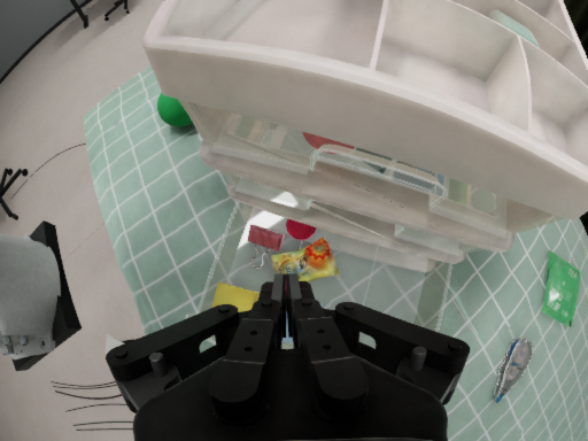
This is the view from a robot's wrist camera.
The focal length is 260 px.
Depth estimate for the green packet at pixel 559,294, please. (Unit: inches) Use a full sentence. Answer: The range from the camera to the green packet at pixel 559,294 is 8.5in.
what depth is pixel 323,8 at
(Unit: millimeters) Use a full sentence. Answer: From the lens, pixel 323,8 is about 106mm away.
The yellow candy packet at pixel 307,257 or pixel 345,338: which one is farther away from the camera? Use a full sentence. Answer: For the yellow candy packet at pixel 307,257 versus pixel 345,338, the deeper object is the yellow candy packet at pixel 307,257.
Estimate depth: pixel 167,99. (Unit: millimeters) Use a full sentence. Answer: Looking through the camera, pixel 167,99 is about 266mm away.
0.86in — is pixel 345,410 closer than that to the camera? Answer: No
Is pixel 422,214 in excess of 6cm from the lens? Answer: Yes
